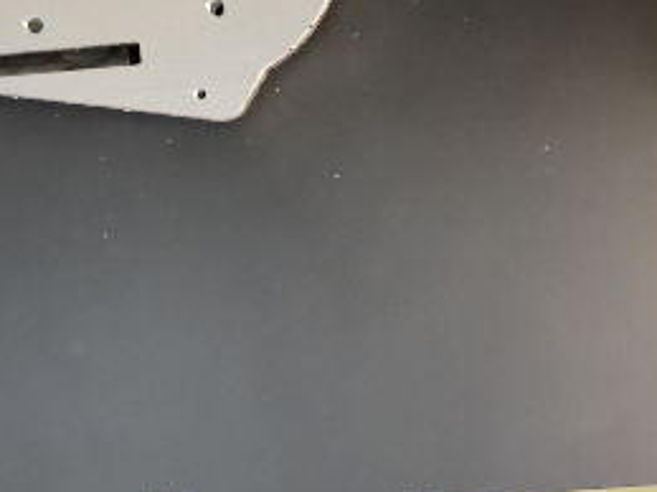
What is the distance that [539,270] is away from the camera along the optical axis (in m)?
0.512

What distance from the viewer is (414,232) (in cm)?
51.2

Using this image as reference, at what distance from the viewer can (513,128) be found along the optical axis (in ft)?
1.643

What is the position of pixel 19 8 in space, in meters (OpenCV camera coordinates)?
(-0.170, -0.128, 0.485)

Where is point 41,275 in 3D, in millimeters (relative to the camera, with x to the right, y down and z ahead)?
(-175, 19, 527)

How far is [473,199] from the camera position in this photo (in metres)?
0.508

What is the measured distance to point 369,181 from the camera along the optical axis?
0.509 meters

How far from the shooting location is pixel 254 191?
0.513 m

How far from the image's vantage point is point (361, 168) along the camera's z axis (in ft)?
1.668

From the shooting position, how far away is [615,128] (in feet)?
1.634

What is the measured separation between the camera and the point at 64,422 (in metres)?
0.541
